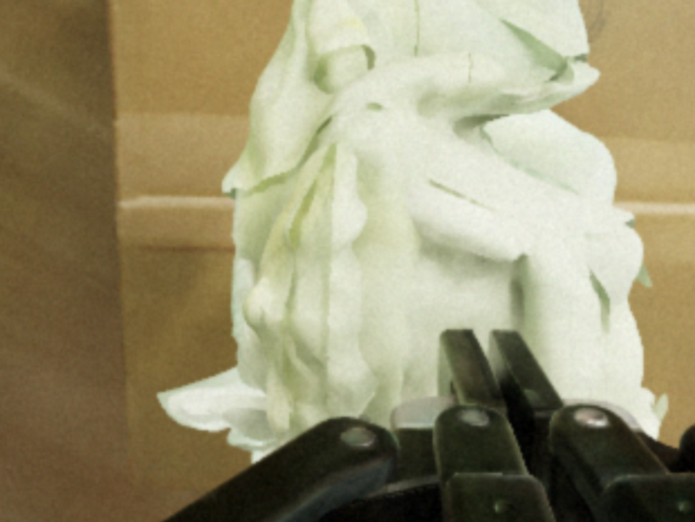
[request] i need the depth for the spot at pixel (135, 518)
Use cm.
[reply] 76.9 centimetres
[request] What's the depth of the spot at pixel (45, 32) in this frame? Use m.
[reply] 0.649 metres
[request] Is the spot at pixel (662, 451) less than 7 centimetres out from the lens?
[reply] no
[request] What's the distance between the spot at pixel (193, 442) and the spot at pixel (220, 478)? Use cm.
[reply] 2.7 centimetres
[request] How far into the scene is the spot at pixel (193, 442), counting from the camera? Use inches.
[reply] 18.1 inches
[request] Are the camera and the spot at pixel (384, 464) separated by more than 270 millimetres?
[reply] no
